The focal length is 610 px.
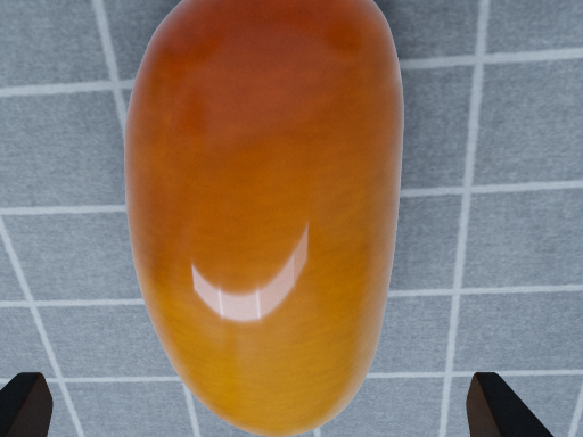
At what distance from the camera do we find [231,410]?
0.14 meters

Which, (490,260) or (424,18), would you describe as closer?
(424,18)

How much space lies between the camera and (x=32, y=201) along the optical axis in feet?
0.60

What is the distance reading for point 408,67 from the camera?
6.14 inches

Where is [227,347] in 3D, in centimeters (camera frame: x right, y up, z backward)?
(-1.3, -2.6, -12.4)

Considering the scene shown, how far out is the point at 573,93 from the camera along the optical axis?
6.19 inches

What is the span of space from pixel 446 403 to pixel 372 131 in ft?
0.47

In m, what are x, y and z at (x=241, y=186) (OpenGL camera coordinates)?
(-0.009, 0.006, -0.106)

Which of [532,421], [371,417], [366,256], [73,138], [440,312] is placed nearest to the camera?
[532,421]

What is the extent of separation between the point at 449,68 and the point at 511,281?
7.3 cm

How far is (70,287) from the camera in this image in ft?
0.66

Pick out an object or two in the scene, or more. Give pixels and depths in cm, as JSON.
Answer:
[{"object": "orange mango", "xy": [293, 264], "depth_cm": 11.4}]

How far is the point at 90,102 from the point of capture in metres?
0.16

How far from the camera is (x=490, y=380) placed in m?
0.11

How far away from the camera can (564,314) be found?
19.6cm

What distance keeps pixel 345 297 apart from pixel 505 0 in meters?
0.08

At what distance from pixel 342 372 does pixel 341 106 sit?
0.212ft

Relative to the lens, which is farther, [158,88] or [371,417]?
[371,417]
